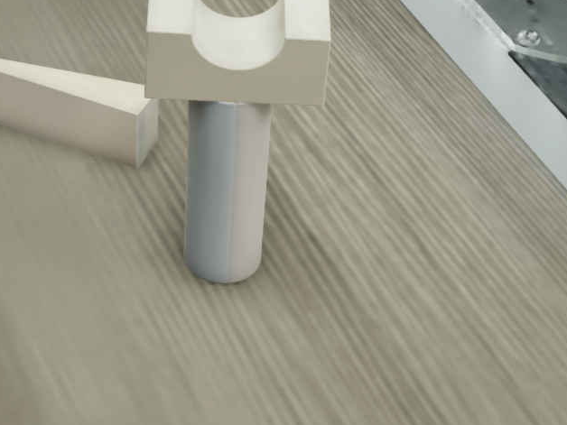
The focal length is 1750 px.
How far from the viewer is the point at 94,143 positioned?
707 mm

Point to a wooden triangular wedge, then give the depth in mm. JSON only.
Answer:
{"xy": [26, 96], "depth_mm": 704}

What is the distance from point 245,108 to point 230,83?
1.3 centimetres

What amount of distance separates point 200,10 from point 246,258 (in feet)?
0.339

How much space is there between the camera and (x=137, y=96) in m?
0.695

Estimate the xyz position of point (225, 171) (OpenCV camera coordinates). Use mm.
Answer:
(-21, -14, 622)

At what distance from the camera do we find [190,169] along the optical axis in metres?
0.633

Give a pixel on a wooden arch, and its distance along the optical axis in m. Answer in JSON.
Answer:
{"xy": [232, 57], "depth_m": 0.594}

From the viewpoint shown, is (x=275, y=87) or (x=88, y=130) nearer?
(x=275, y=87)

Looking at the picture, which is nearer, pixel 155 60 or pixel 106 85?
pixel 155 60

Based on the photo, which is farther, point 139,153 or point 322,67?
point 139,153

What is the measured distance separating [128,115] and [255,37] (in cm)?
10.5

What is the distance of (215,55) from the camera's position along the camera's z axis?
23.26 inches

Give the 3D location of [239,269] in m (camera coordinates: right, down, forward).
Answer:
(-0.016, 0.021, 0.657)

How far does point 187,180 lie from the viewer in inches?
25.19

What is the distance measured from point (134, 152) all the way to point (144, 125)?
0.012 metres

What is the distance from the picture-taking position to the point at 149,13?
1.917 feet

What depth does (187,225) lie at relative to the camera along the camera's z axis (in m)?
0.653

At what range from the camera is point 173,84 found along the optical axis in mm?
594
